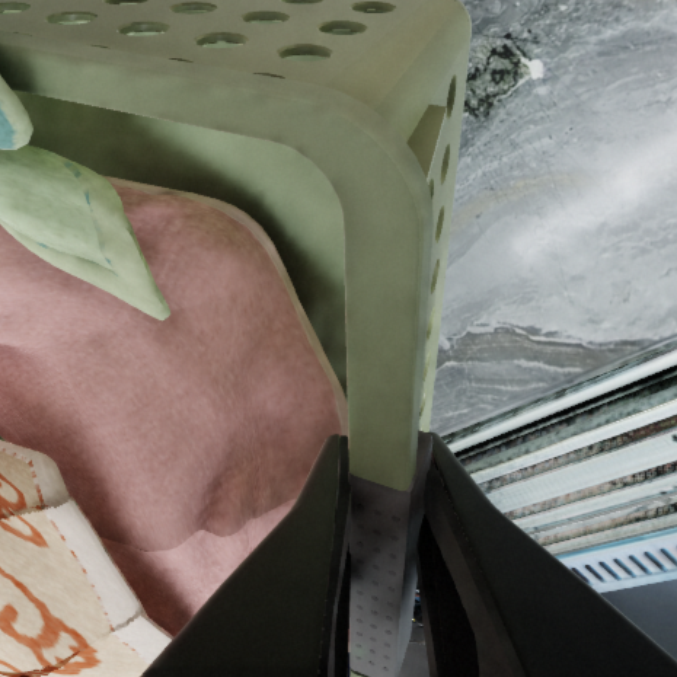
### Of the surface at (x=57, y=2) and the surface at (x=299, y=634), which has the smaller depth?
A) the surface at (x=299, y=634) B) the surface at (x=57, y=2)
A

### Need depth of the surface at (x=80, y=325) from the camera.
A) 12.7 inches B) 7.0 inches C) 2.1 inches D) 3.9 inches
B

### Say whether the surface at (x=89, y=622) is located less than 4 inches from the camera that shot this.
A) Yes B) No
B

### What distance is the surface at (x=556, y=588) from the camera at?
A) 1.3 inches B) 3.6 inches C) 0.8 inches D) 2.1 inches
B

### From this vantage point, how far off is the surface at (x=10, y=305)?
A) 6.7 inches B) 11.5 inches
A

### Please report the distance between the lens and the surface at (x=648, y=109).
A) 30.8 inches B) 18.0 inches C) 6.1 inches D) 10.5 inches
D

